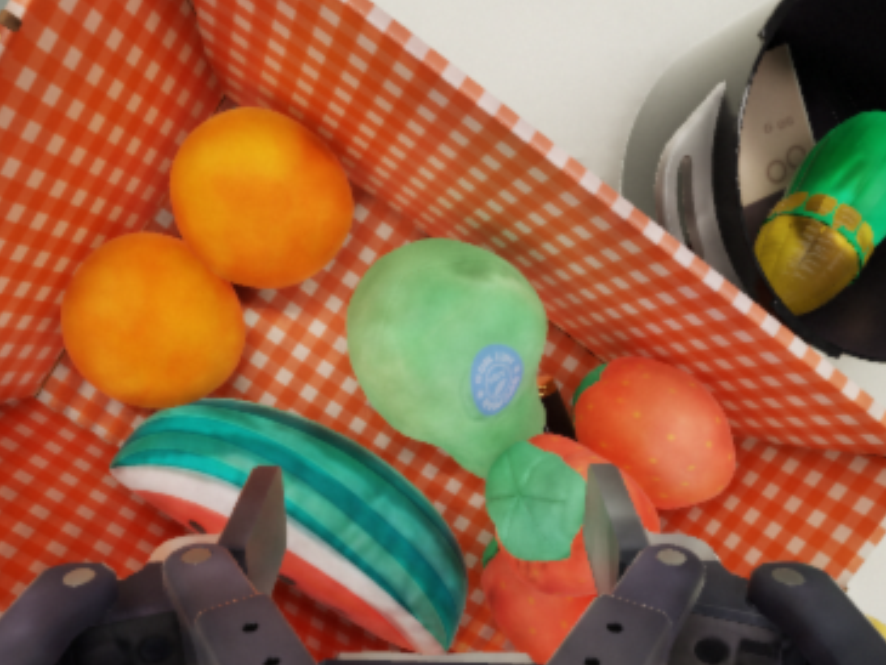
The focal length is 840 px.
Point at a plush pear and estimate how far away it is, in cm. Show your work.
Position in the image: (406, 331)
Opposite edges: (386, 420), (526, 280)
Apparent size = sqrt((526 - 386)**2 + (420 - 280)**2) = 198 px
Actual size ~ 6.0 cm
Distance = focal length * actual size / apparent size = 840 * 6.0 / 198 = 25.5 cm
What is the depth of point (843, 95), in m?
0.312
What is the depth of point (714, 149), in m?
0.229
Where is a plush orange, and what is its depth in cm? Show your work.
Position in the image: (115, 299)
Opposite edges: (82, 264), (218, 385)
Apparent size = sqrt((218 - 82)**2 + (385 - 264)**2) = 182 px
Actual size ~ 5.5 cm
Distance = focal length * actual size / apparent size = 840 * 5.5 / 182 = 25.4 cm
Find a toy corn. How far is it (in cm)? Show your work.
Position in the image: (867, 149)
Opposite edges: (794, 175), (881, 239)
Apparent size = sqrt((881 - 794)**2 + (239 - 175)**2) = 108 px
Actual size ~ 3.5 cm
Distance = focal length * actual size / apparent size = 840 * 3.5 / 108 = 27.2 cm
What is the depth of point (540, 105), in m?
0.304
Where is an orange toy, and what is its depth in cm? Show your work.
Position in the image: (265, 183)
Opposite edges: (191, 132), (324, 265)
Apparent size = sqrt((324 - 191)**2 + (265 - 132)**2) = 188 px
Actual size ~ 5.6 cm
Distance = focal length * actual size / apparent size = 840 * 5.6 / 188 = 25.0 cm
